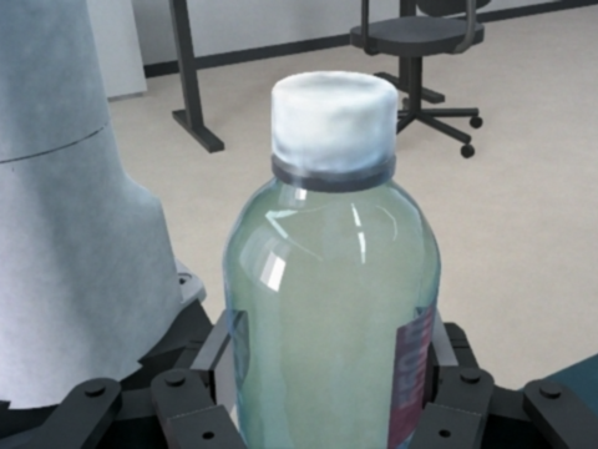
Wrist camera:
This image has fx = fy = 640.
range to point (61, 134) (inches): 12.9
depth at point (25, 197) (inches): 12.8
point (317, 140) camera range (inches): 5.7
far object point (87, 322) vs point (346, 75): point (87, 322)
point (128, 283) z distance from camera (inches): 15.0
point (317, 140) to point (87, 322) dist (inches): 10.3
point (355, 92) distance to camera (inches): 5.8
